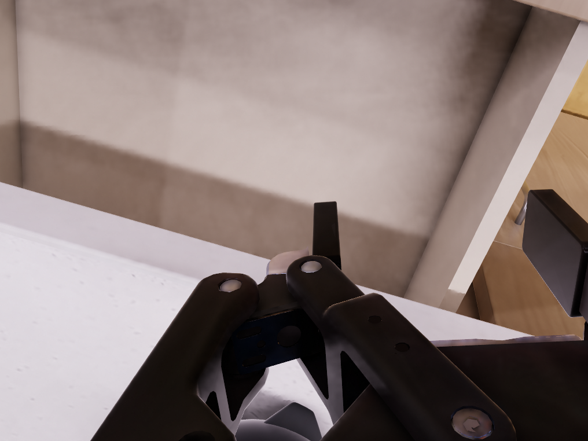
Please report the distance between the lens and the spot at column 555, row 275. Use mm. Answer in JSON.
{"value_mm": 141}
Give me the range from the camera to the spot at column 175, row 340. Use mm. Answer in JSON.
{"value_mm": 101}
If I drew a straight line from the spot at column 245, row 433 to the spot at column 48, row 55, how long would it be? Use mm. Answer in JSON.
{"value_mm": 316}
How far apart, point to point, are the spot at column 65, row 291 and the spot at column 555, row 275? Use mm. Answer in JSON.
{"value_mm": 259}
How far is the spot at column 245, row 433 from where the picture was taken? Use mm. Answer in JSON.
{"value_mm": 284}
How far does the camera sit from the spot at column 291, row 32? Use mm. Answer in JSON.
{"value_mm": 372}
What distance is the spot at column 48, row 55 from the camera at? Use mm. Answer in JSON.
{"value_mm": 412}
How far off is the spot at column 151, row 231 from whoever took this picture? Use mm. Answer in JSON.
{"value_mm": 312}
